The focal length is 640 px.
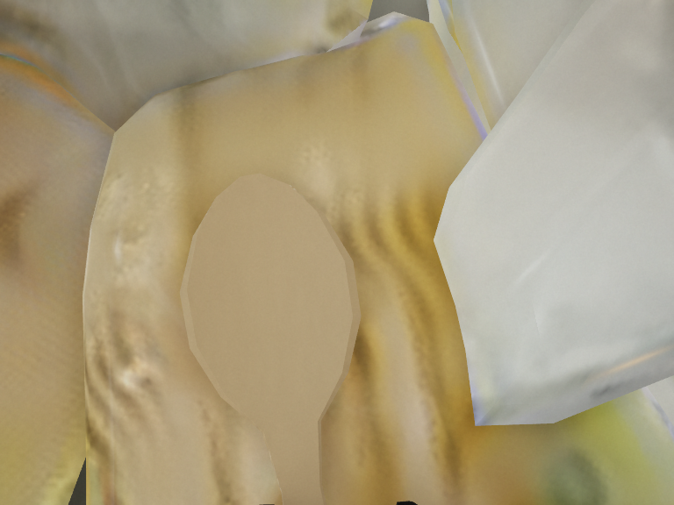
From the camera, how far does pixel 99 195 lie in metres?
0.127

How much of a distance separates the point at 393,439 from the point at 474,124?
64 millimetres

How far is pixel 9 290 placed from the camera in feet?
0.410

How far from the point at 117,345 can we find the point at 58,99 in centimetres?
6.3

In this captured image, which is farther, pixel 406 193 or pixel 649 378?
pixel 406 193

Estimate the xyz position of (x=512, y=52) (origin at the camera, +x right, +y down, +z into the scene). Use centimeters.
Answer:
(3.3, -3.8, 12.1)

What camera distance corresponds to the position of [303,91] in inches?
5.17

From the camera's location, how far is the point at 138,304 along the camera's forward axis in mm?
115

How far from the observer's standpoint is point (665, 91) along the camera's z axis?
0.105 metres

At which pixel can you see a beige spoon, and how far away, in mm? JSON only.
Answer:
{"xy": [275, 347], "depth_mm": 112}

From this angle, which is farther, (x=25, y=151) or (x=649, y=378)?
(x=25, y=151)

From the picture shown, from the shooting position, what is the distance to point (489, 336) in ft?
0.362

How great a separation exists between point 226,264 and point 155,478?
0.039 m

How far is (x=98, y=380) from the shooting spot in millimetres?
117

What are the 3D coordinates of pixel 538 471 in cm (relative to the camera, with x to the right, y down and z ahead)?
(3.4, 3.7, 11.0)

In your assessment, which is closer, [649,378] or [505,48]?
[649,378]

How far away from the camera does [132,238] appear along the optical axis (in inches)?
4.66

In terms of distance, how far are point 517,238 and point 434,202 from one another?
0.018m
